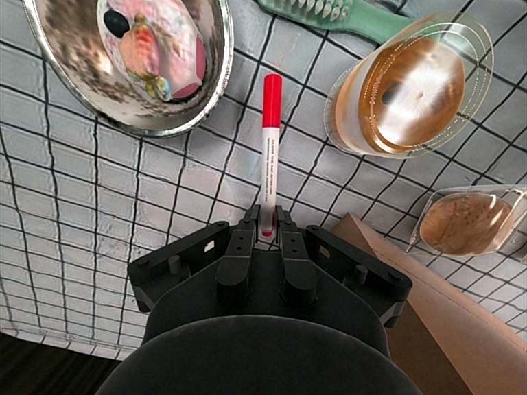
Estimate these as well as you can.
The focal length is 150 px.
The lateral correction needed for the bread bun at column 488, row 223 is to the right.
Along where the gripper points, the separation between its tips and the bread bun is 6mm.
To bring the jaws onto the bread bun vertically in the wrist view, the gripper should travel 7mm down.
